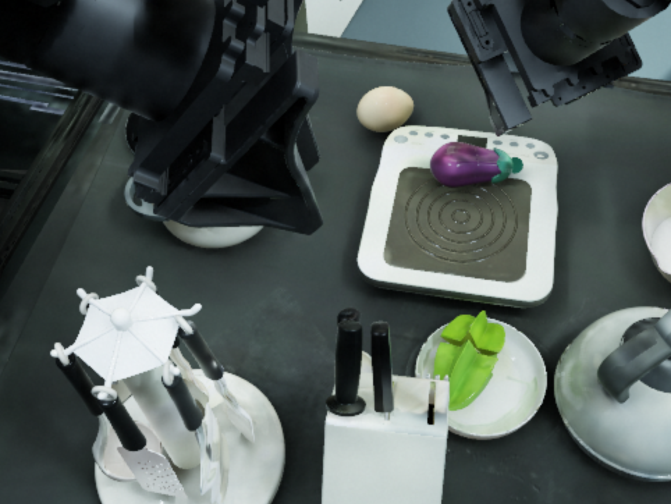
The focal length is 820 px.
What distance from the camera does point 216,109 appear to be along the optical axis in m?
0.313

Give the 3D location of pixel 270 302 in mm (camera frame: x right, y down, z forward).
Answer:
(-54, 42, 690)

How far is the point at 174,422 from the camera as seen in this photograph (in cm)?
53.2

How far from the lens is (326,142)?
2.599 ft

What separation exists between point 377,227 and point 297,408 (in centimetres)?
16.4

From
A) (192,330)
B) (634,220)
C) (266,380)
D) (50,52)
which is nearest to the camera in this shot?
(50,52)

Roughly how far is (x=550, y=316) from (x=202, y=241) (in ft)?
0.972

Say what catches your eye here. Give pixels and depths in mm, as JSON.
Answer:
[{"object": "egg", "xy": [386, 102], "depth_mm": 762}, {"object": "perforated kitchen utensil", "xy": [131, 455], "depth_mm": 513}, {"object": "purple eggplant", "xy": [457, 167], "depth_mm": 684}, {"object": "kitchen turner", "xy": [209, 446], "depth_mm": 534}]

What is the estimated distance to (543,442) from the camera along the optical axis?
0.611 meters

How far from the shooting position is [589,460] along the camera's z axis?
602 millimetres

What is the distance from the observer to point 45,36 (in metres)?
0.292

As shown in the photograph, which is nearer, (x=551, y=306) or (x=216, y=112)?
(x=216, y=112)

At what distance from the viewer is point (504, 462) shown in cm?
60.3

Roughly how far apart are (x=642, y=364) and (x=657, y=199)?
0.219 metres

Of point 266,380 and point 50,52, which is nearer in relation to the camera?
point 50,52

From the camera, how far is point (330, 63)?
85.7cm

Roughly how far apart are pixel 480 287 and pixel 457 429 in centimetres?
11.5

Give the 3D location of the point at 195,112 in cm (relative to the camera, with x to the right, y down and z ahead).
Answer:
(-5.4, -5.4, 31.4)
